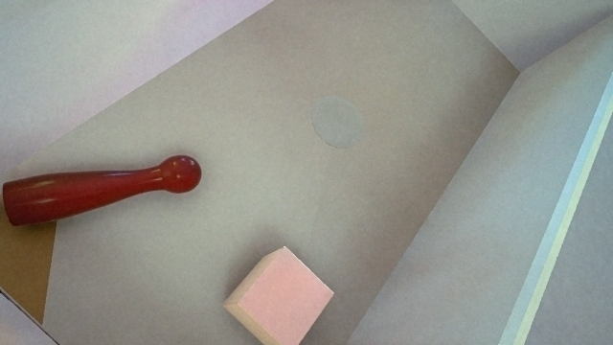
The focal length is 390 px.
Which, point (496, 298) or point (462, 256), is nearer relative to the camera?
point (496, 298)

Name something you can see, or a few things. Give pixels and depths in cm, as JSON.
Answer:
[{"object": "dark red bowling pin", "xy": [32, 208], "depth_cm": 14.3}, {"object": "light wooden block", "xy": [282, 315], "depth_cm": 15.0}]

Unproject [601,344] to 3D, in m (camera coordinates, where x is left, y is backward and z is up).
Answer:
(-0.654, -0.863, -0.382)

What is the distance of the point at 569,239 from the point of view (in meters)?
0.935

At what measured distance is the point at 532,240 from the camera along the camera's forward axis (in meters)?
0.139

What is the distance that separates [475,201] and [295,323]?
11.1cm

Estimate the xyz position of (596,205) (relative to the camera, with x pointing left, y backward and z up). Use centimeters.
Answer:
(-75.7, -101.5, -8.6)

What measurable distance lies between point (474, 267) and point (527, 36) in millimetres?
223

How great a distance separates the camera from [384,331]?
17.0 cm

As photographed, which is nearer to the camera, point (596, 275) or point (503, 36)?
point (503, 36)

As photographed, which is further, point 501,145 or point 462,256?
point 501,145

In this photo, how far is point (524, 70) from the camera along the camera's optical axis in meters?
0.311

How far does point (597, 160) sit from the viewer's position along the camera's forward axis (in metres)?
1.081

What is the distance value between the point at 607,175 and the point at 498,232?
118.8 centimetres

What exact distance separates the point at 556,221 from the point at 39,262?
7.70 inches

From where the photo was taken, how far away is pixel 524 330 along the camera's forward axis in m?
0.116

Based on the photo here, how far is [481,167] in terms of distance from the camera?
0.227 meters

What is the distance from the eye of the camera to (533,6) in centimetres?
27.8
